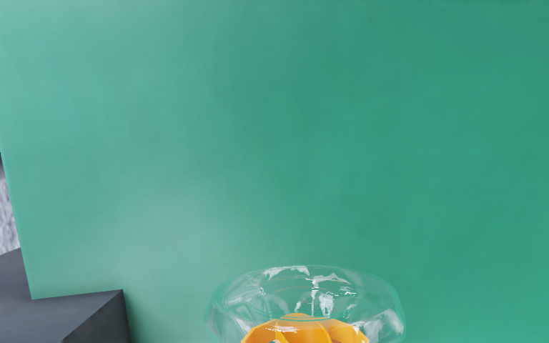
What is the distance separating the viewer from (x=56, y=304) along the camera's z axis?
0.176 meters

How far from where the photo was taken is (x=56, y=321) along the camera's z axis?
0.155 meters

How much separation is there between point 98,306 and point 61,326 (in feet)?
0.057

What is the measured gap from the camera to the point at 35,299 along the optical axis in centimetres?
18.6

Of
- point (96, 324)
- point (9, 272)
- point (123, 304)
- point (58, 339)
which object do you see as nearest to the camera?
point (58, 339)

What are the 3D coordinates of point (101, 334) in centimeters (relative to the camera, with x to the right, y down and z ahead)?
(-6.4, 6.1, 16.2)

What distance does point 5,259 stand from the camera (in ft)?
0.948

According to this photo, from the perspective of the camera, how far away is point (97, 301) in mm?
172

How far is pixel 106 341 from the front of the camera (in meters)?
0.165

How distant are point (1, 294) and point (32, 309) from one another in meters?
0.043

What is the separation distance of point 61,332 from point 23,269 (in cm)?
13.1

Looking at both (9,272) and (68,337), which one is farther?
(9,272)

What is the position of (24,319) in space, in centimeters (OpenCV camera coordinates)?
(-9.3, 5.5, 16.2)

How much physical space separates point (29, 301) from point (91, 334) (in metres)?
0.048

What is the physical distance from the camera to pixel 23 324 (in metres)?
0.156

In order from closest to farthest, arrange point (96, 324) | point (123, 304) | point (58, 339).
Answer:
point (58, 339)
point (96, 324)
point (123, 304)

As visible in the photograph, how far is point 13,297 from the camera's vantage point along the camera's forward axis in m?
0.194

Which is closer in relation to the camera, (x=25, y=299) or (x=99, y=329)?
(x=99, y=329)

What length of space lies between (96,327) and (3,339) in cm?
2.9

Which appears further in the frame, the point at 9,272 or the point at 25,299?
the point at 9,272

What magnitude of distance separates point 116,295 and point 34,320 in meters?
0.030

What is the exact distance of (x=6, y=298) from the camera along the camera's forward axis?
0.638 feet

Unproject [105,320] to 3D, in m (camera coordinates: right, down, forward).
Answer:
(-0.065, 0.057, 0.166)
